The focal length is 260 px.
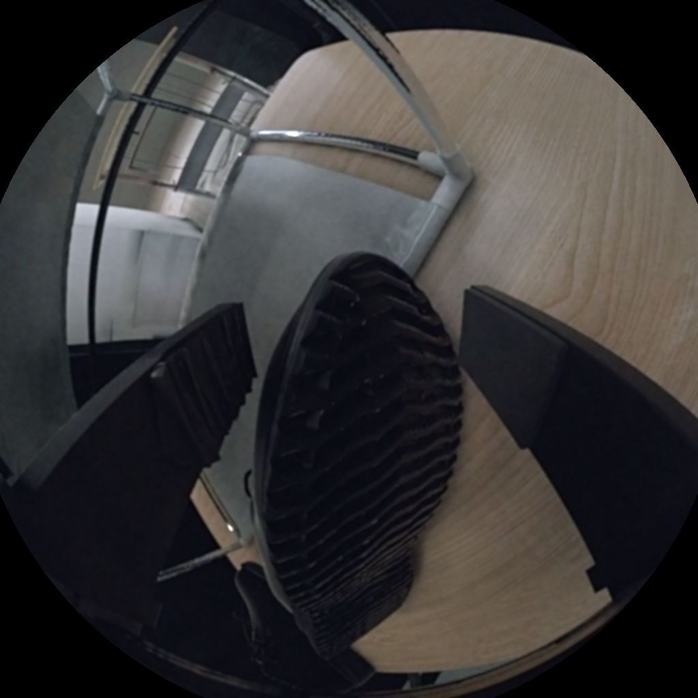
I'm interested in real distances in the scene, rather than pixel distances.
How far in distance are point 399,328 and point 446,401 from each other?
41 millimetres

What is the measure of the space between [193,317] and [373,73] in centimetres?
34.2

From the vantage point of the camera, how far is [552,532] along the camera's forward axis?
8.8cm

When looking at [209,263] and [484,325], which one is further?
[209,263]

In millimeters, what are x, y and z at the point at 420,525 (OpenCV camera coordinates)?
(38, 95, 113)

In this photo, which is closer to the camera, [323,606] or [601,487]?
[601,487]

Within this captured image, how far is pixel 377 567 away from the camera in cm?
9.8

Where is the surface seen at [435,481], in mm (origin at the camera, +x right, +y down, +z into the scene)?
(43, 66, 114)

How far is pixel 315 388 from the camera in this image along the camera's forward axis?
6.7cm

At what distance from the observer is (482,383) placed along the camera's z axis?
69mm

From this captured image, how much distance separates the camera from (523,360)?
0.159 feet

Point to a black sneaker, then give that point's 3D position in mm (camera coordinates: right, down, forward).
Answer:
[330,369], at (-5, 5, 68)

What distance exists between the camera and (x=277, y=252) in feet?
0.635

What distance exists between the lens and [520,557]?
97mm

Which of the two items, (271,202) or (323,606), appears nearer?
(323,606)

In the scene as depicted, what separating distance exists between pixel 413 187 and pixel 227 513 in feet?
1.461

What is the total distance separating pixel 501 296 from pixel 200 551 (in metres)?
1.497

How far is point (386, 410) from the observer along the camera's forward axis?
0.274 feet
